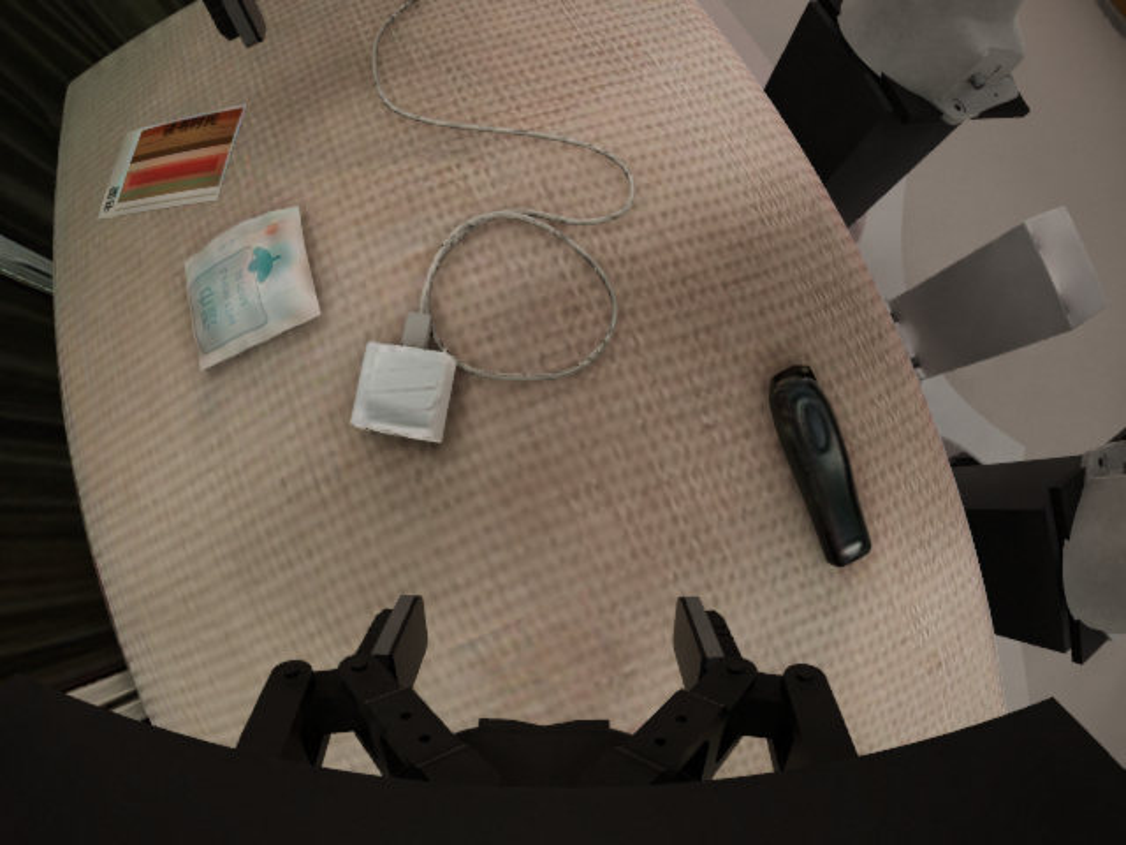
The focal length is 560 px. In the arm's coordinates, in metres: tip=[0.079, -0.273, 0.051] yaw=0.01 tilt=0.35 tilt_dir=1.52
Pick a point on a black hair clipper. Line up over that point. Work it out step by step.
Black hair clipper: pixel (801, 409)
Where the gripper would land: (549, 562)
Error right in the image ~ 0.148 m
Error up in the image ~ 0.088 m
Image right, in the arm's axes = (cos(yaw), sin(yaw)) = (cos(0.01), sin(0.01)) = (1.000, 0.010)
Image up, in the arm's axes = (-sin(yaw), cos(yaw)) = (-0.010, 1.000)
Move = error right * image right + error up * image up = 0.148 * (1.000, 0.010) + 0.088 * (-0.010, 1.000) = (0.147, 0.089) m
Target = tip + move = (0.079, -0.273) + (0.147, 0.089) = (0.226, -0.184) m
Length of the move = sqrt(0.147**2 + 0.089**2) = 0.172 m
Lined up before the move (within 0.02 m)? 0.172 >= 0.02, so no
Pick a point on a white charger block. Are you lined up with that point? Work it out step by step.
White charger block: pixel (421, 381)
Where the gripper would land: (549, 562)
Error right in the image ~ -0.072 m
Error up in the image ~ 0.103 m
Image right, in the arm's axes = (cos(yaw), sin(yaw)) = (cos(0.01), sin(0.01)) = (1.000, 0.010)
Image up, in the arm's axes = (-sin(yaw), cos(yaw)) = (-0.010, 1.000)
Move = error right * image right + error up * image up = -0.072 * (1.000, 0.010) + 0.103 * (-0.010, 1.000) = (-0.073, 0.102) m
Target = tip + move = (0.079, -0.273) + (-0.073, 0.102) = (0.006, -0.171) m
Length of the move = sqrt((-0.073)**2 + 0.102**2) = 0.125 m
Lined up (within 0.02 m)? 0.125 >= 0.02, so no
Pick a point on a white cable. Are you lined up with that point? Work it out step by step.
White cable: pixel (518, 212)
Where the gripper would land: (549, 562)
Error right in the image ~ -0.021 m
Error up in the image ~ 0.219 m
Image right, in the arm's axes = (cos(yaw), sin(yaw)) = (cos(0.01), sin(0.01)) = (1.000, 0.010)
Image up, in the arm's axes = (-sin(yaw), cos(yaw)) = (-0.010, 1.000)
Move = error right * image right + error up * image up = -0.021 * (1.000, 0.010) + 0.219 * (-0.010, 1.000) = (-0.023, 0.219) m
Target = tip + move = (0.079, -0.273) + (-0.023, 0.219) = (0.056, -0.054) m
Length of the move = sqrt((-0.023)**2 + 0.219**2) = 0.220 m
Lined up (within 0.02 m)? 0.220 >= 0.02, so no
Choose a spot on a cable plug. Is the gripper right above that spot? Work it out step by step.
Cable plug: pixel (417, 340)
Where the gripper would land: (549, 562)
Error right in the image ~ -0.078 m
Error up in the image ~ 0.129 m
Image right, in the arm's axes = (cos(yaw), sin(yaw)) = (cos(0.01), sin(0.01)) = (1.000, 0.010)
Image up, in the arm's axes = (-sin(yaw), cos(yaw)) = (-0.010, 1.000)
Move = error right * image right + error up * image up = -0.078 * (1.000, 0.010) + 0.129 * (-0.010, 1.000) = (-0.079, 0.128) m
Target = tip + move = (0.079, -0.273) + (-0.079, 0.128) = (0.000, -0.145) m
Length of the move = sqrt((-0.079)**2 + 0.128**2) = 0.150 m
Lined up (within 0.02 m)? 0.150 >= 0.02, so no
